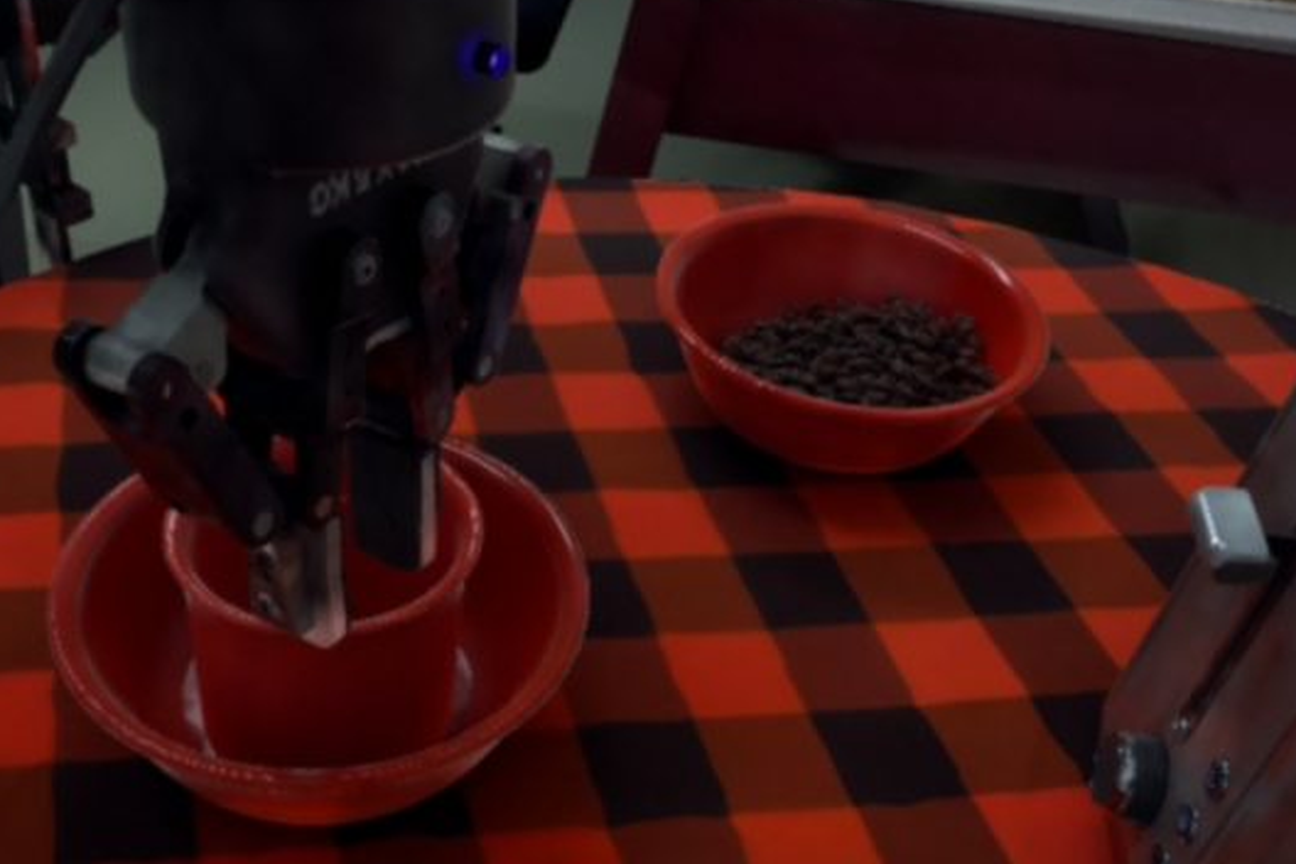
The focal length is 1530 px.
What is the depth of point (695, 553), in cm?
58.1
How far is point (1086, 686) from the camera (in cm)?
54.2
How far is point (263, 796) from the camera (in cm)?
42.6
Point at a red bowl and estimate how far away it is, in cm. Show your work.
Pixel: (857, 244)
Endpoints: (678, 337), (1050, 337)
Apparent span = 1050 - 678 = 372 px
Actual span: about 15.5 cm
Depth = focal length * actual span / apparent span = 1530 * 15.5 / 372 = 63.8 cm
